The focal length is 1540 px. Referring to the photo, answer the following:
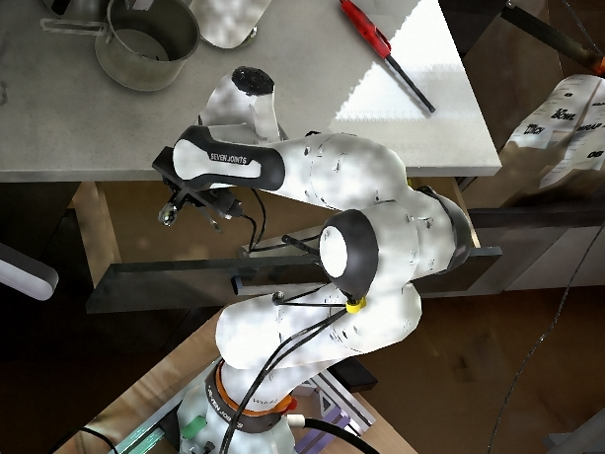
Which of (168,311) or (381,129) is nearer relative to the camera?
(381,129)

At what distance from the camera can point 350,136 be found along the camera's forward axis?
2.144m

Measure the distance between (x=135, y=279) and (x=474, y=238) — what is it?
727 mm

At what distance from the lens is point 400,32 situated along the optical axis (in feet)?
10.214

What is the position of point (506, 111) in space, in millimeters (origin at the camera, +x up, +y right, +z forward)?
(247, 436, 3290)

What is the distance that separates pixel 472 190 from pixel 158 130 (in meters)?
0.958

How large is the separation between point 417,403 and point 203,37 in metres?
1.309

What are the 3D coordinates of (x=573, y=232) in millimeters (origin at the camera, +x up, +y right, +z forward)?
(-14, 684, 3886)

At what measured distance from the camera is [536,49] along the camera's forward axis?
3.206 meters

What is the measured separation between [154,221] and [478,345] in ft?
4.588

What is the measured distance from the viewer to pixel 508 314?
13.394 ft

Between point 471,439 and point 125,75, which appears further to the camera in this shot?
point 471,439

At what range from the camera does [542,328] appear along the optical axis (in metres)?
4.106

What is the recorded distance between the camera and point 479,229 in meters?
3.706

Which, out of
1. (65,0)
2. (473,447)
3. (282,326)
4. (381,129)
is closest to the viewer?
(282,326)

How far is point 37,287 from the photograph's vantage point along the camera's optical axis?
1784 mm

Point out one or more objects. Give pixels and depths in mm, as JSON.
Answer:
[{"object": "steel saucepan", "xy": [122, 33], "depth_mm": 2800}, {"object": "red handled lighter", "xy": [377, 42], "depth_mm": 3039}]

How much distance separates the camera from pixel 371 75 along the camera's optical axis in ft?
9.889
